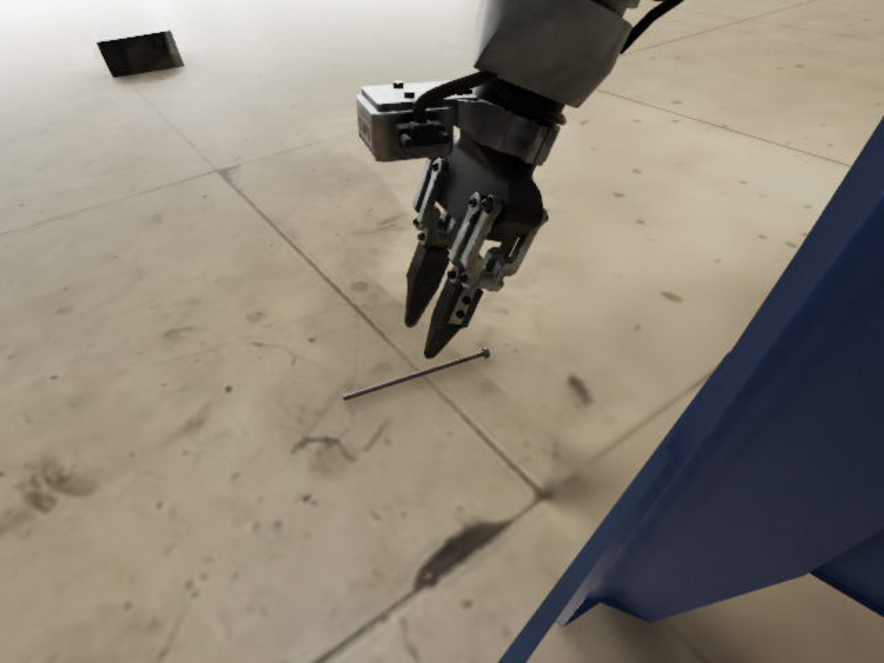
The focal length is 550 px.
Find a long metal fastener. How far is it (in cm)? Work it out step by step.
Pixel: (485, 351)
Edge pixels: (346, 400), (488, 352)
Size in the image = √((488 - 346)² + (400 - 352)²) = 150 px
True size ≈ 10.9 cm
Distance = focal length · true size / size in the image = 550 · 10.9 / 150 = 40.0 cm
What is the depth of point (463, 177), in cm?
31.6
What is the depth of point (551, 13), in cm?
24.2
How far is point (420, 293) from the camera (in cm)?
37.2
